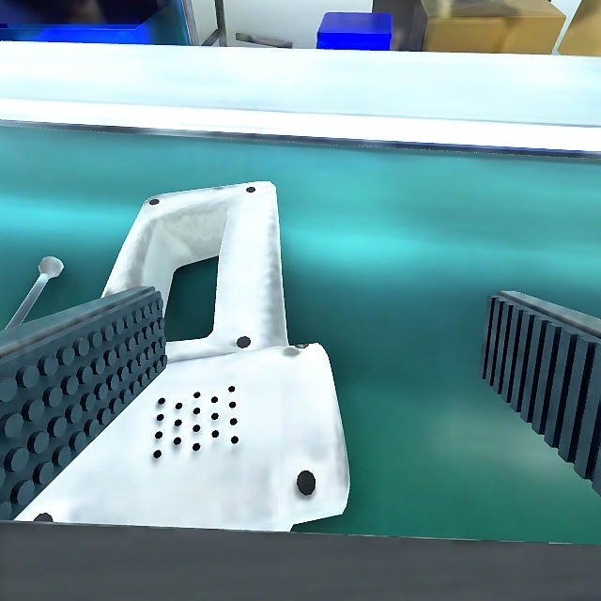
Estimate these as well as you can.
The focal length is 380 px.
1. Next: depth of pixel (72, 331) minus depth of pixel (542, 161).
-257 mm.
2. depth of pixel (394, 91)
420 mm.
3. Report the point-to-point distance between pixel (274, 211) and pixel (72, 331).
171 mm.
